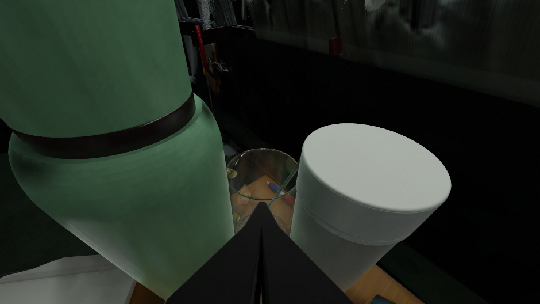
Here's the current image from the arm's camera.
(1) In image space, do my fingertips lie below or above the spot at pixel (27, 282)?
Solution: above
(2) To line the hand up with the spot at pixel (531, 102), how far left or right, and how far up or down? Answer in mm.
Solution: right by 275 / up by 45
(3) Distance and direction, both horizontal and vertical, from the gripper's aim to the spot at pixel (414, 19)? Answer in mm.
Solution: right by 190 / up by 129
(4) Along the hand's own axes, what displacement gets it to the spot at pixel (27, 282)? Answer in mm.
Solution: left by 260 / down by 132 / forward by 30
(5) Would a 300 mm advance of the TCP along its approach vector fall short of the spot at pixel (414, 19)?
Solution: no
